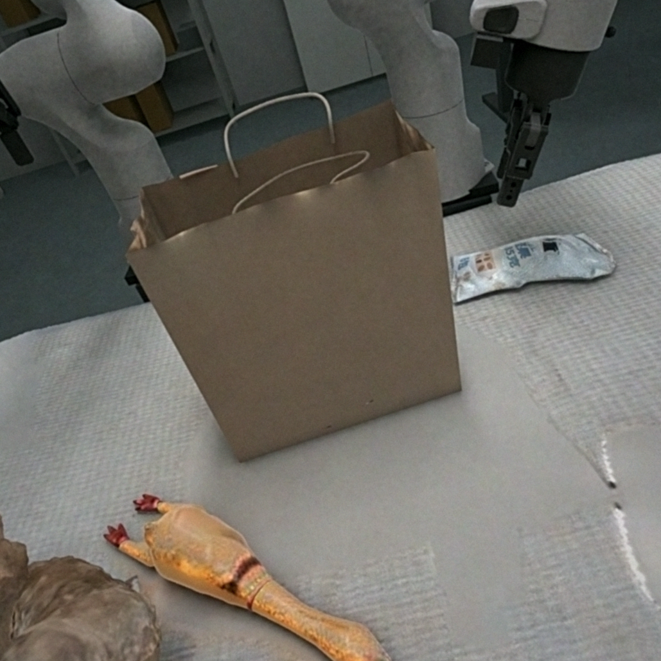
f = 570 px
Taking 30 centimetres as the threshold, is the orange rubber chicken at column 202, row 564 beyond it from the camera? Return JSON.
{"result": true}
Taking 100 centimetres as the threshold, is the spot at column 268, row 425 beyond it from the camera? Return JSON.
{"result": false}
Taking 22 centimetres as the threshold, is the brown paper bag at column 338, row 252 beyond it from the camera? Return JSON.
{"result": true}
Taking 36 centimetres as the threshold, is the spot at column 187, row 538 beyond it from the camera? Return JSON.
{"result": true}
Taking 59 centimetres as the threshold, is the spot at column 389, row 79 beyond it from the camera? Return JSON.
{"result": true}
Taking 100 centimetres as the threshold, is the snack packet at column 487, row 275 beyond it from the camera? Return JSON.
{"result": false}
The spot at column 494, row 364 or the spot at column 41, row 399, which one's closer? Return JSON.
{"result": "spot at column 494, row 364"}
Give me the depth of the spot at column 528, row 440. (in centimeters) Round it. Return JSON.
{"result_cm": 56}
